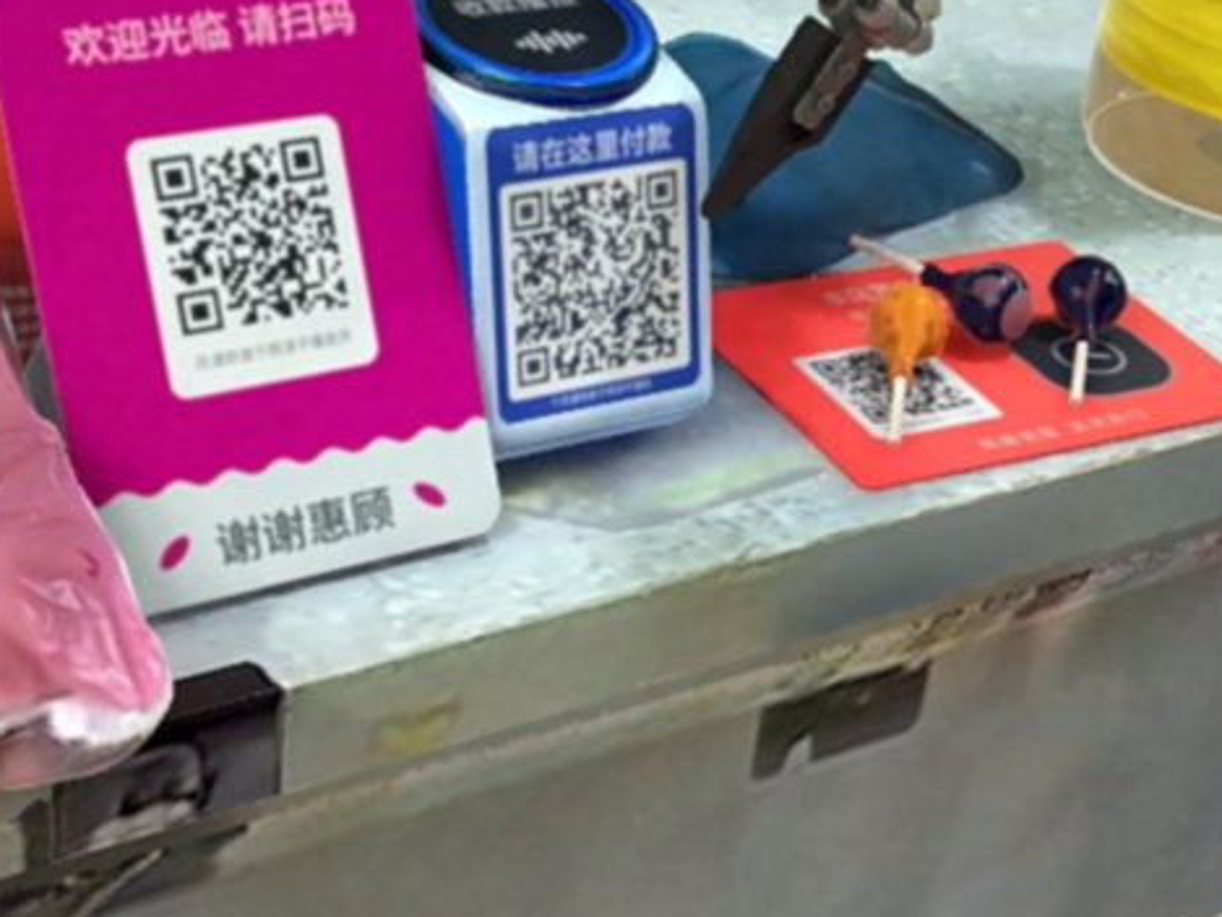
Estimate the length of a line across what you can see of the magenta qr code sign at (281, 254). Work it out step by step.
Actual span: about 11.4 cm
Opposite edges: (37, 298), (453, 224)
Span in the image = sqrt((453 - 37)^2 + (298 - 224)^2) = 423 px
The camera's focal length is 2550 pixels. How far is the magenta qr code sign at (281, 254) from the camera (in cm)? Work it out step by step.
Depth = focal length * actual span / span in the image = 2550 * 11.4 / 423 = 68.7 cm
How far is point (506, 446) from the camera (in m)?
0.701
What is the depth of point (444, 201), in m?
0.678
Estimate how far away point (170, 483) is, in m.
0.638
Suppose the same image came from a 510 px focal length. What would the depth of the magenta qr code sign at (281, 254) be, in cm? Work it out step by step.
Depth = focal length * actual span / span in the image = 510 * 11.4 / 423 = 13.7 cm
